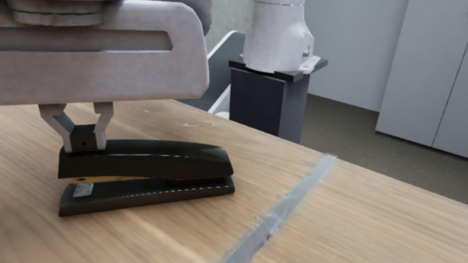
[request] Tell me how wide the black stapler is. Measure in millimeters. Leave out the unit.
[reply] 61
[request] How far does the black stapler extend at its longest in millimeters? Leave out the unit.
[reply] 137
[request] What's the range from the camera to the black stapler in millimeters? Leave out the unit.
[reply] 295
